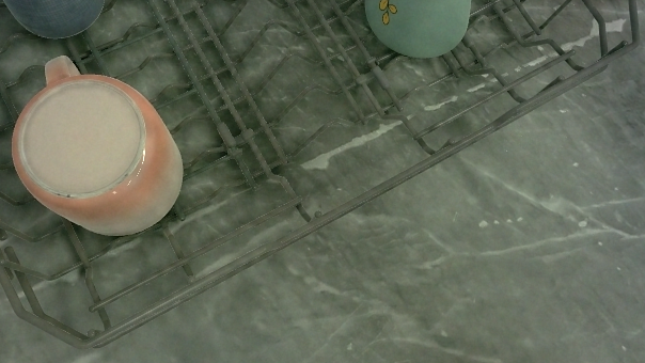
The straight-line distance between point (x=42, y=290) and the dark wire dish rack at (x=451, y=146) is 29.1 centimetres.
From the viewpoint of this photo, point (x=482, y=222) is 45.1 centimetres away.
The range from the camera to the dark wire dish rack at (x=451, y=146) is 37.1 centimetres.
Comparing point (x=611, y=205) with point (x=42, y=290), the nearer to the camera is point (x=42, y=290).
In this image, the depth of point (x=461, y=98) is roughly 47.6 centimetres.
